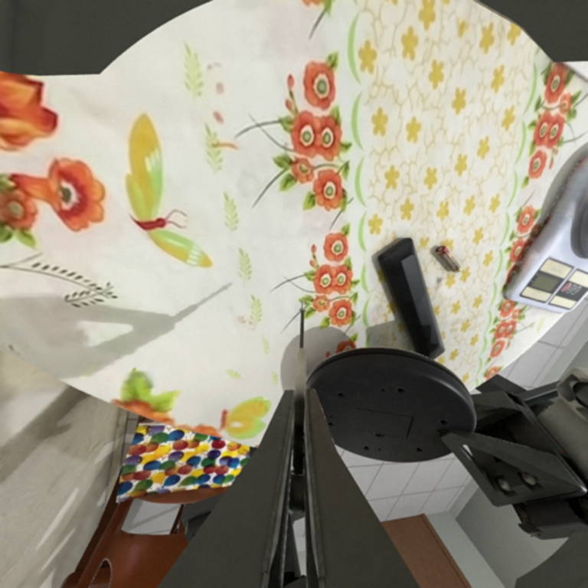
Query: Less than 20 inches between the lens and pixel 455,219?
Result: yes
Query: Estimate the distance that separates pixel 516,123 and pixel 300,468. I need it in inches.
Result: Roughly 13.9 inches in a straight line.
Query: How far does the long black bar at 413,309 lie from the point of view of this shot? I need it in inches.
Result: Estimated at 8.3 inches.
Query: Compute the depth of pixel 166,379 in camera coordinates. I need it in inches.
Result: Its depth is about 7.2 inches.
Query: Which is closer: pixel 300,468, pixel 121,571?
Result: It looks like pixel 300,468 is nearer.
